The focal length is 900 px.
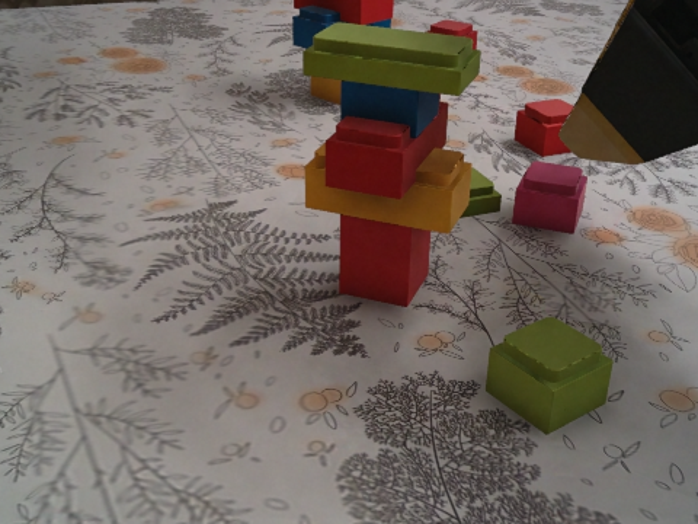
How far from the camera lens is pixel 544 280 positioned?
0.409m

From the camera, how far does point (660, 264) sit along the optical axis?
423 mm

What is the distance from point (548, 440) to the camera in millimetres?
311

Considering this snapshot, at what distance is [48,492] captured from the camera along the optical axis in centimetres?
28.6

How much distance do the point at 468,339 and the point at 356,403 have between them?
63mm

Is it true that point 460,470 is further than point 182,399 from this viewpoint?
No

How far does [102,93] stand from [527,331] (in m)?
0.409

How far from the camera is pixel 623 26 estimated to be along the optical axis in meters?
0.334

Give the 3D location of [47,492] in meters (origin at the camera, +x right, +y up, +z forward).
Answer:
(-0.095, -0.073, 0.286)

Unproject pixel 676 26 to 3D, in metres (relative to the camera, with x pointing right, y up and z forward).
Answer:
(0.124, 0.089, 0.339)

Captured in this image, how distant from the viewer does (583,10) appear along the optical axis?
87.4 centimetres

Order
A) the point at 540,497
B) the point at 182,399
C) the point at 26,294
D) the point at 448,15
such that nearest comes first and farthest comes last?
the point at 540,497
the point at 182,399
the point at 26,294
the point at 448,15

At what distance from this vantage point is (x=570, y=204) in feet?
1.453

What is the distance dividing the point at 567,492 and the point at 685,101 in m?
0.155

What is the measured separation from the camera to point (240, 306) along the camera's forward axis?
386mm

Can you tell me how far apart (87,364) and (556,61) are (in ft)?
1.634

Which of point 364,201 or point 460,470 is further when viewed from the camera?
point 364,201
